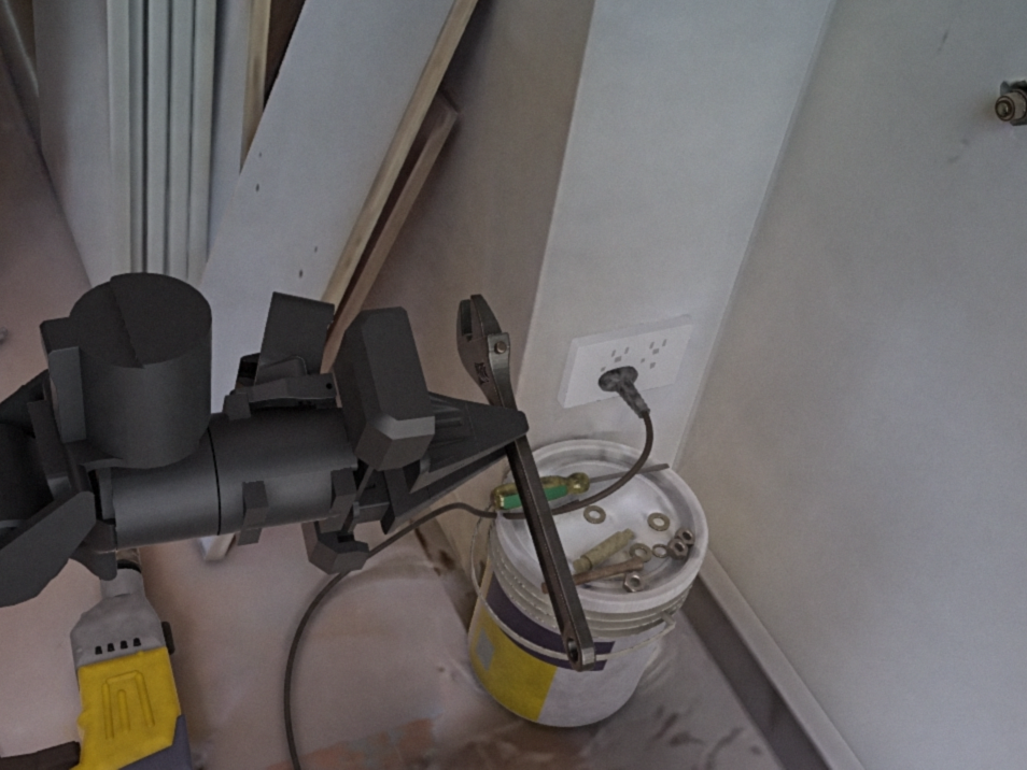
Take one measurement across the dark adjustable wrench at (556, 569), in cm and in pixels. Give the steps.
Physical size ≈ 11.6 cm
Endpoints: (516, 439), (587, 670)
Size in the image = √((587 - 516)² + (670 - 439)²) = 242 px
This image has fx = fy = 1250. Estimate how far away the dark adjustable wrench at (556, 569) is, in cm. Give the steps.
Distance = focal length · physical size / size in the image = 1250 · 11.6 / 242 = 59.9 cm
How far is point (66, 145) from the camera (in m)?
1.535
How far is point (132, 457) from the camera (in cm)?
52.2
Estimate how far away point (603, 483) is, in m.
1.103
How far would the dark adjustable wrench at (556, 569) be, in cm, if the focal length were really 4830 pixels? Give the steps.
Distance = focal length · physical size / size in the image = 4830 · 11.6 / 242 = 231.5 cm
